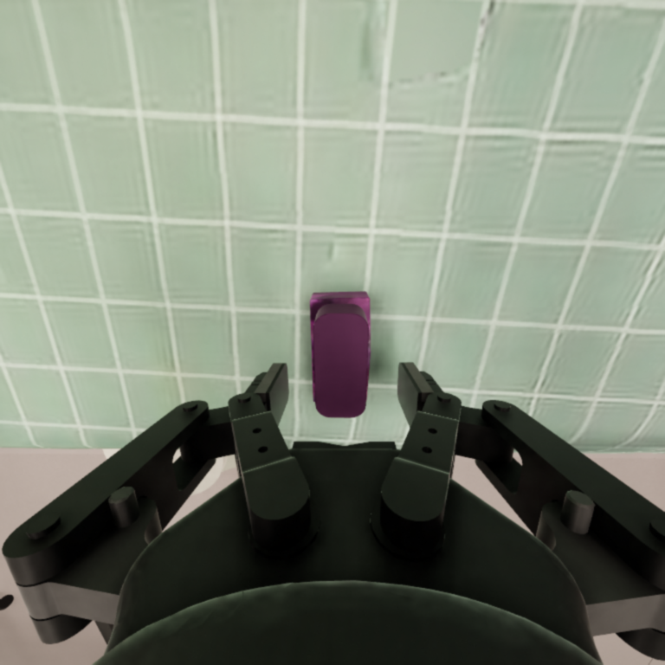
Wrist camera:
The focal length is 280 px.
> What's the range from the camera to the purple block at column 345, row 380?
5.6 in
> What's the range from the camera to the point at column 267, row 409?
4.7 in
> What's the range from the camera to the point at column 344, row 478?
2.8 in
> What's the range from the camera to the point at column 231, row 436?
4.2 in
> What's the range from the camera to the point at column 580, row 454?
3.0 in
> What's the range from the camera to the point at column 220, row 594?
1.9 in
